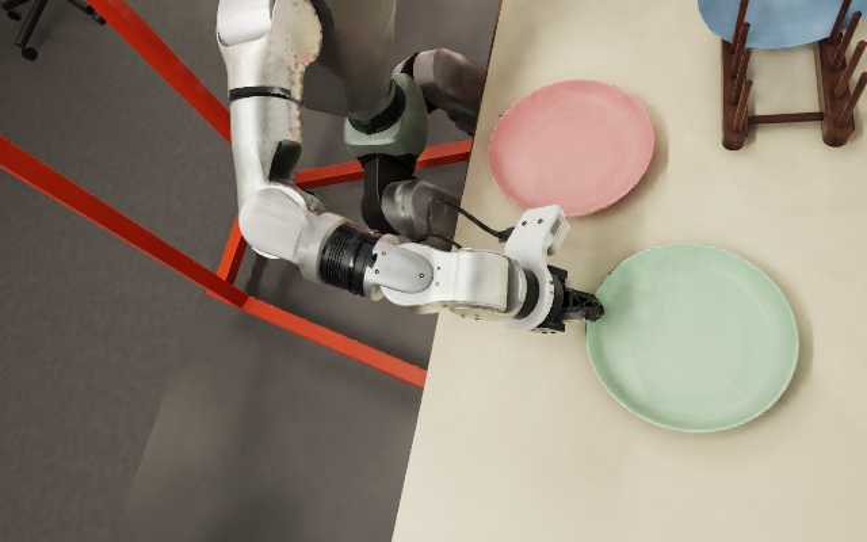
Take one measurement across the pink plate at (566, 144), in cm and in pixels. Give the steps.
Physical size ≈ 19.5 cm
Edge pixels: (487, 148), (654, 148)
Size in the image = 654 − 487 = 167 px
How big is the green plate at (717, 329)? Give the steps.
Physical size ≈ 19.1 cm
Edge pixels: (692, 243), (692, 432)
Size in the image = 432 − 243 = 189 px
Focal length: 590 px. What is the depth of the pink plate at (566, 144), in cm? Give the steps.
Depth = focal length × physical size / size in the image = 590 × 19.5 / 167 = 68.9 cm
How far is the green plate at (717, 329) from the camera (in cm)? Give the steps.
Depth = focal length × physical size / size in the image = 590 × 19.1 / 189 = 59.6 cm
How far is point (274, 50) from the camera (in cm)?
52.6
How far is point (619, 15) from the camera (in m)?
0.795
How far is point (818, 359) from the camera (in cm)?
56.0
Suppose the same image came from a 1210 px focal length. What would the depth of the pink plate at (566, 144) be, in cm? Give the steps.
Depth = focal length × physical size / size in the image = 1210 × 19.5 / 167 = 141.3 cm
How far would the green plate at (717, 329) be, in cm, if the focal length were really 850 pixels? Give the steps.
Depth = focal length × physical size / size in the image = 850 × 19.1 / 189 = 85.9 cm
